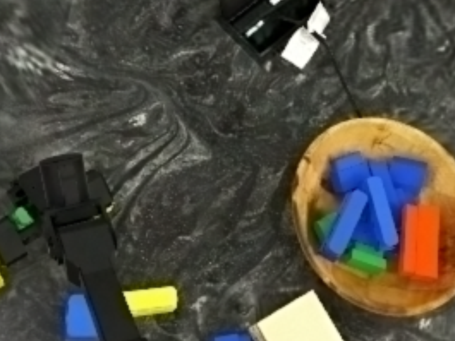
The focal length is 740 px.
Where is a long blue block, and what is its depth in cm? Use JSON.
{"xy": [354, 201], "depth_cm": 126.6}
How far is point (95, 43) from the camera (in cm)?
133.3
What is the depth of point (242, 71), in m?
1.40
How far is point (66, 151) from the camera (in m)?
1.24
